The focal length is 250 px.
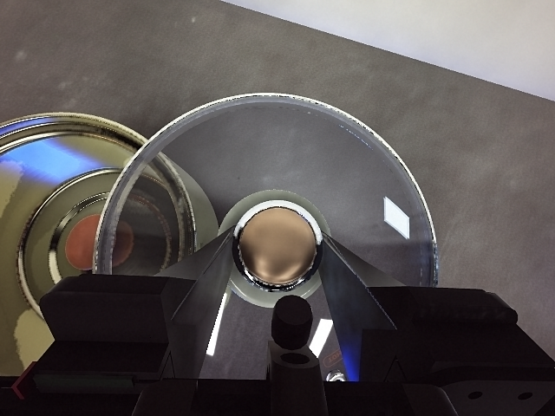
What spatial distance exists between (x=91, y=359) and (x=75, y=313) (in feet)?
0.04

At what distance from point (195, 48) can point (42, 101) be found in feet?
0.79

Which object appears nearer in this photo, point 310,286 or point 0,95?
point 310,286

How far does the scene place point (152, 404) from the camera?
0.04m

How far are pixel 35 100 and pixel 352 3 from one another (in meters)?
0.49

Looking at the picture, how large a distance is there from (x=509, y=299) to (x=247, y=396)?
47.0cm

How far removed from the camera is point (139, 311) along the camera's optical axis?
0.06m

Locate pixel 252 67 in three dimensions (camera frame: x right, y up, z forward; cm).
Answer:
(-4.0, 22.6, 39.9)

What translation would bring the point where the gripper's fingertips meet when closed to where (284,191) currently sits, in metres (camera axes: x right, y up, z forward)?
(0.005, 0.027, 0.015)

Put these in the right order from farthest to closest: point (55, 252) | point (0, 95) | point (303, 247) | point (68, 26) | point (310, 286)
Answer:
point (68, 26), point (0, 95), point (55, 252), point (310, 286), point (303, 247)

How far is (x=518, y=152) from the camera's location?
1.326 ft

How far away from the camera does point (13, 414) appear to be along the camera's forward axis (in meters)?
0.06

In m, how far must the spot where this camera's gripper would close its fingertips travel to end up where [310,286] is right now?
0.04

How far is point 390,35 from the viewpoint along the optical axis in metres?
0.40

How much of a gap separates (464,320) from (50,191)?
0.40m

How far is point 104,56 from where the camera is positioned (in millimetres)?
384

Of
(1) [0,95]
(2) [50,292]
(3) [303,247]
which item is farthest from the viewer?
(1) [0,95]

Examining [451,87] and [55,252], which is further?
[451,87]

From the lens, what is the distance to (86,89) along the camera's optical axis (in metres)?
0.37

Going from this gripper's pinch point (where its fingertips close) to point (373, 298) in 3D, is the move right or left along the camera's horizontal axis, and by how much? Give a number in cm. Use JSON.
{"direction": "right", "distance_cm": 3.2}

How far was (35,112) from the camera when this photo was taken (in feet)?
1.19

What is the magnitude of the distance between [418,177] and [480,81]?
21.5 cm

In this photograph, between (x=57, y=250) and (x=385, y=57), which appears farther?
(x=385, y=57)

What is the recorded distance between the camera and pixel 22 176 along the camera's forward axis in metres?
0.26

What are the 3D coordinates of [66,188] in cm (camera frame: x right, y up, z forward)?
(-25.6, 2.4, 30.1)

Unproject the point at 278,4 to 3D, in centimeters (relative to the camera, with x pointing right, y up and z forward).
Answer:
(0.2, 32.9, 40.1)

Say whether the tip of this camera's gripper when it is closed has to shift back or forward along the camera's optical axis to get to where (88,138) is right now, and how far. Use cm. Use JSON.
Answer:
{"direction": "forward", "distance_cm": 9.5}
